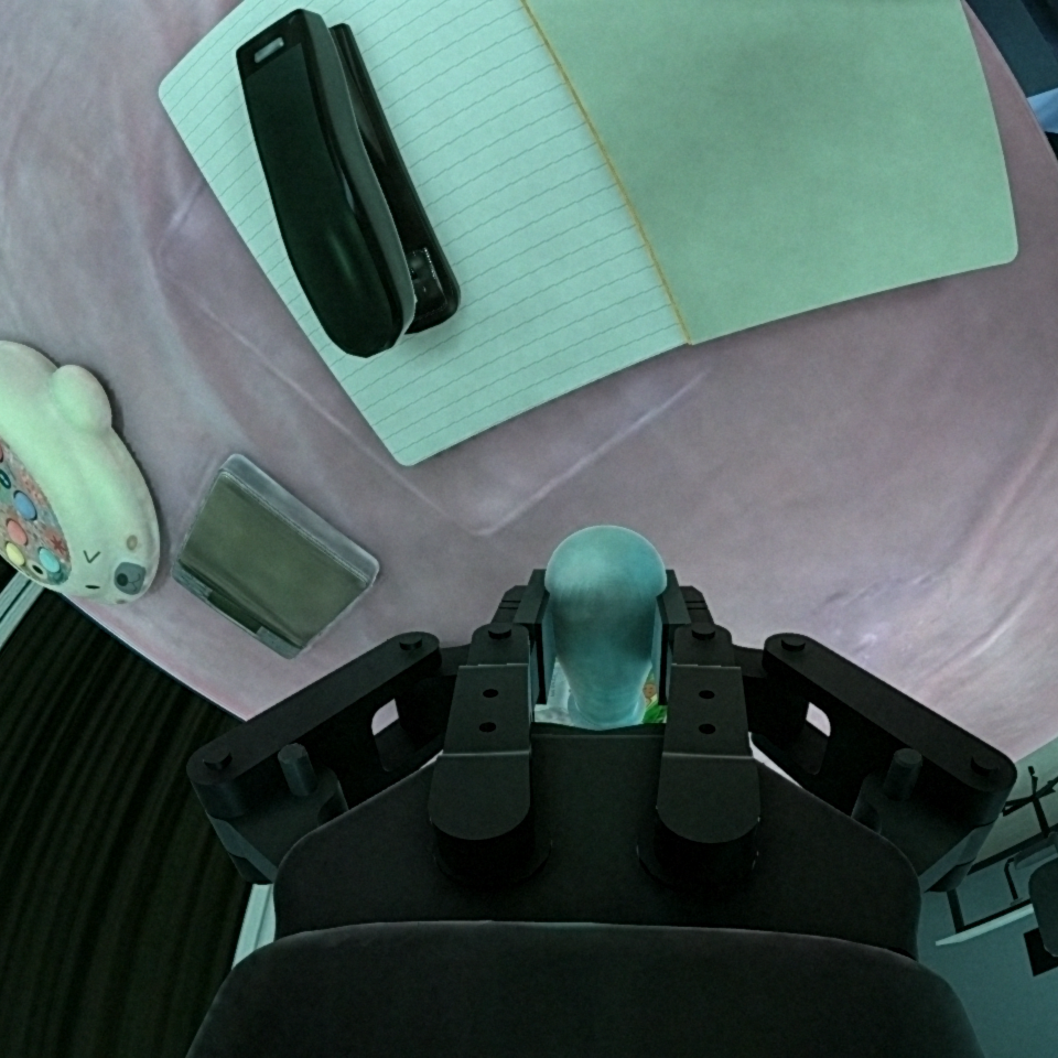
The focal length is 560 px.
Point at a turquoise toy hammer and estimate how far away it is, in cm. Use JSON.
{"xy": [593, 572], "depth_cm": 13.1}
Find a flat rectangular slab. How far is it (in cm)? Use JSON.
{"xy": [256, 559], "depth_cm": 28.0}
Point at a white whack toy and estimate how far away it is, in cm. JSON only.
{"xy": [104, 537], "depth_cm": 24.7}
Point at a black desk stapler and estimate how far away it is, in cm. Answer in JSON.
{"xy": [346, 191], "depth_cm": 11.9}
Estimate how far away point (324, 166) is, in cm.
11.5
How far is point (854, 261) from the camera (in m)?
0.166
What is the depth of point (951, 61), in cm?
11.0
